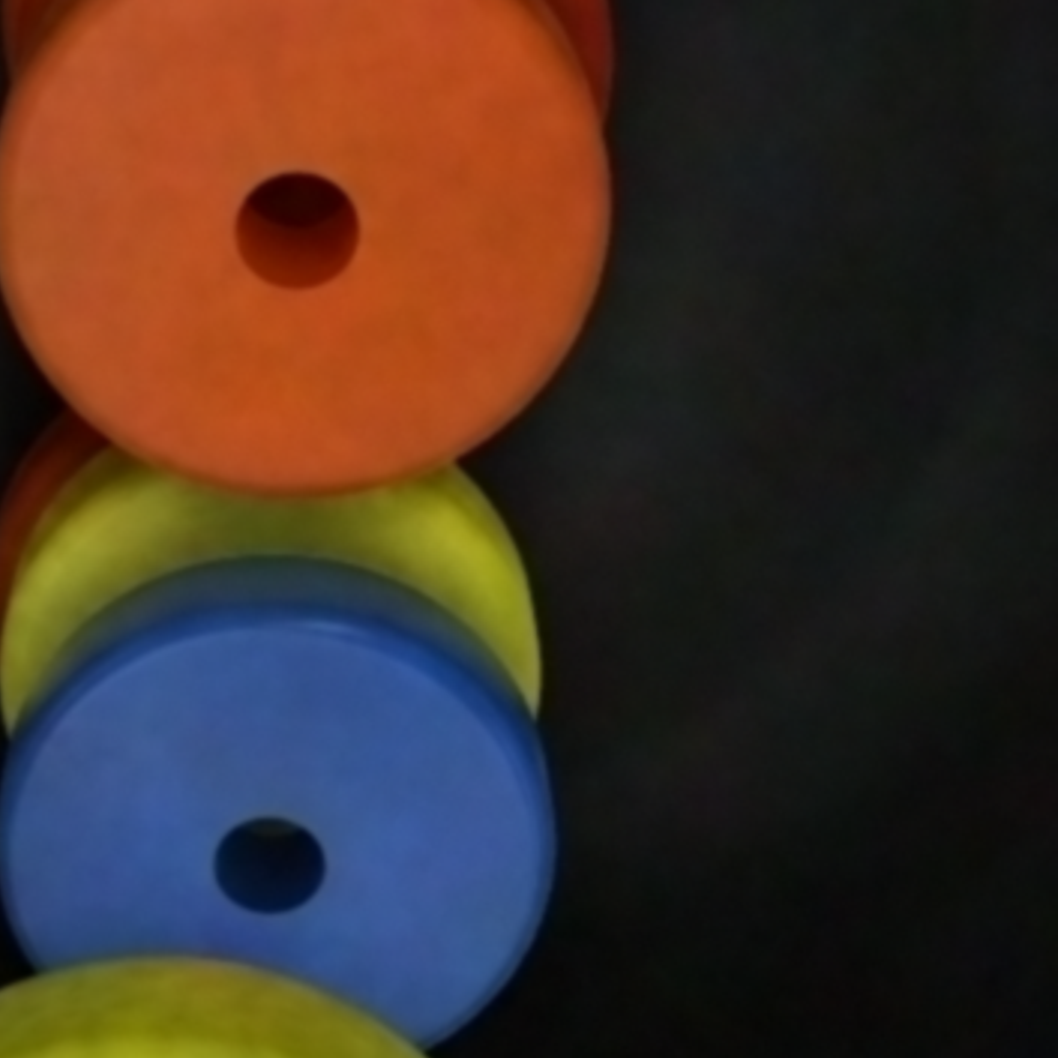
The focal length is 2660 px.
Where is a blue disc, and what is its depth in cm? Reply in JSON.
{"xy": [424, 834], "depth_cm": 17.5}
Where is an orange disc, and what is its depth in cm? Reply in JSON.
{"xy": [130, 238], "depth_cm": 15.8}
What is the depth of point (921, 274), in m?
0.19
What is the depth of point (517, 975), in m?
0.21
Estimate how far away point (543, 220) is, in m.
0.16
